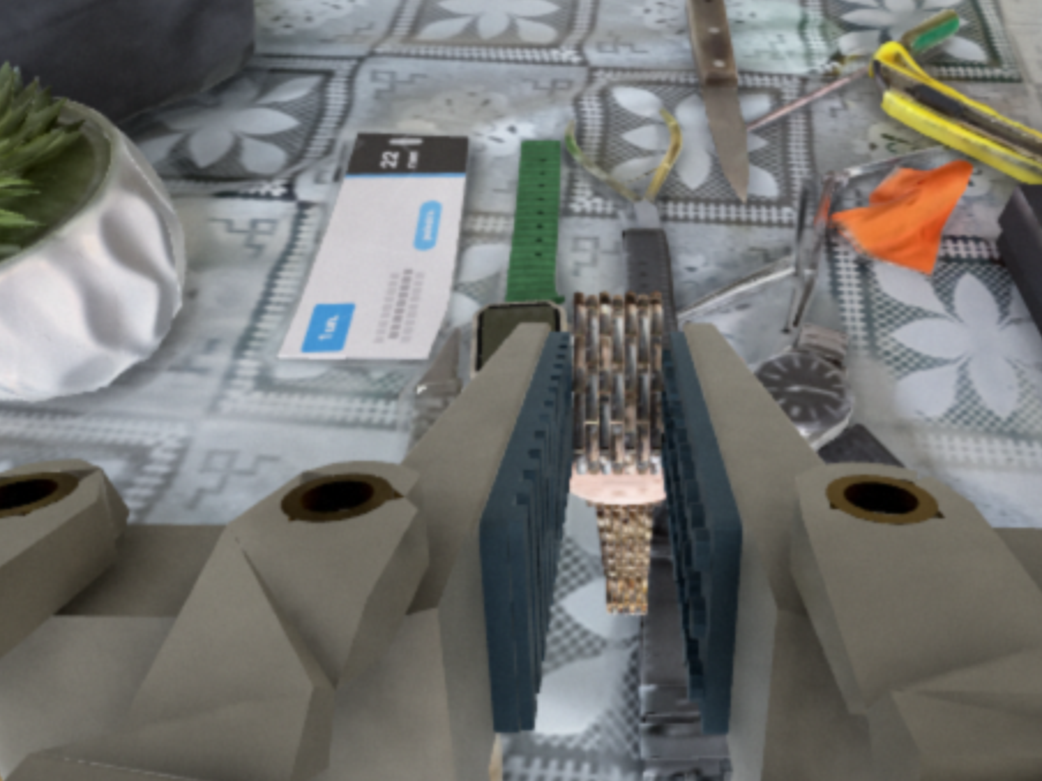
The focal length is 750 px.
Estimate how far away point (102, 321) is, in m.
0.295
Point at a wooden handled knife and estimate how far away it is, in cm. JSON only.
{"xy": [731, 123], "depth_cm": 42.9}
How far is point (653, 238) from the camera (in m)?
0.369
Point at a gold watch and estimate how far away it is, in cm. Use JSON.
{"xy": [607, 427], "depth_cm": 10.1}
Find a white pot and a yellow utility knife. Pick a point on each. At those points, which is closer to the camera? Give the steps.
White pot: pixel (3, 247), depth ≈ 27.0 cm
Yellow utility knife: pixel (934, 120), depth ≈ 41.5 cm
Compare the depths: 27.0 < 41.5
Closer to the camera: white pot
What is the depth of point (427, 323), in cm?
34.7
